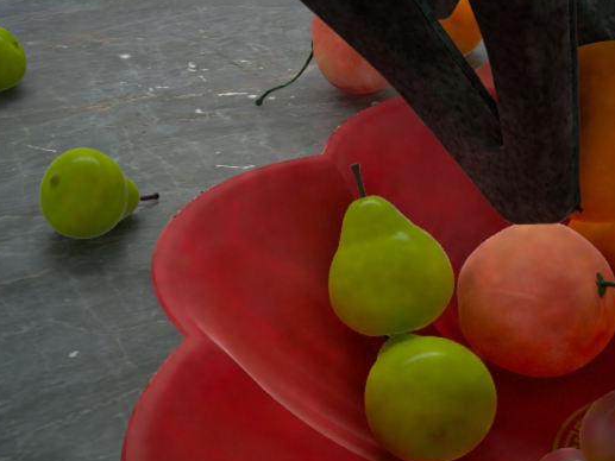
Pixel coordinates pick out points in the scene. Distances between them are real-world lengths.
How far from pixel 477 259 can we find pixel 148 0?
0.373 metres

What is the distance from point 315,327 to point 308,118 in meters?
0.179

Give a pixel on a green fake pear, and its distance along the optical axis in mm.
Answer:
(68,189), 302 mm

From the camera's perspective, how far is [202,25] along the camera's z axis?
0.512m

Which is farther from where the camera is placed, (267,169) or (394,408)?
(267,169)

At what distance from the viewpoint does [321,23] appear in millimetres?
407

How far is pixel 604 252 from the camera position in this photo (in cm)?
25.0

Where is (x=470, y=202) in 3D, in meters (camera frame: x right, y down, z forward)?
(0.051, -0.009, 0.286)

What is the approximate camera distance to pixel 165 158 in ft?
1.223

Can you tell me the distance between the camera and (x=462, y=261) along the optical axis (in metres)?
0.277

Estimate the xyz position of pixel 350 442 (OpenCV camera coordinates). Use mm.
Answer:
(10, 50, 215)

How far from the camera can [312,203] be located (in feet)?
0.831

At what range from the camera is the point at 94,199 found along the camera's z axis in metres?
0.302

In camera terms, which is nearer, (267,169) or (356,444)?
(356,444)

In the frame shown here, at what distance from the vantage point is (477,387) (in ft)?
0.684

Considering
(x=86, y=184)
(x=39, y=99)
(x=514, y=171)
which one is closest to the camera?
(x=514, y=171)

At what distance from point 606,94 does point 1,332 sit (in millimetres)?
194

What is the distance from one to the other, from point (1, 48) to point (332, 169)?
8.99 inches

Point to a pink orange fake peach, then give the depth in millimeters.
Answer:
(551,291), 224 millimeters
